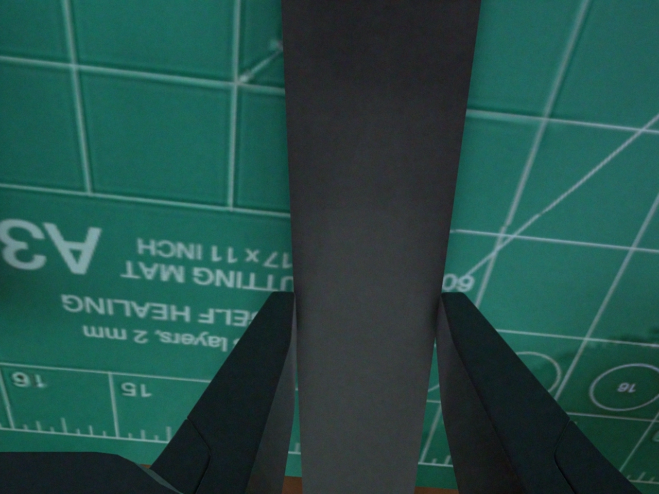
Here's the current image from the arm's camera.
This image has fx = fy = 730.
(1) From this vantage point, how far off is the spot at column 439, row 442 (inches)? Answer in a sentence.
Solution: It's 7.1 in away.
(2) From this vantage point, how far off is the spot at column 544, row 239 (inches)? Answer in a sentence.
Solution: It's 5.4 in away.
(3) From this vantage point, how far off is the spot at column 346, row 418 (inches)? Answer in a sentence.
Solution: It's 5.9 in away.
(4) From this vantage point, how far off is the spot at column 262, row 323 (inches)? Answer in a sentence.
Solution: It's 4.6 in away.
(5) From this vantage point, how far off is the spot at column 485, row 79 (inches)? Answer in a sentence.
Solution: It's 4.6 in away.
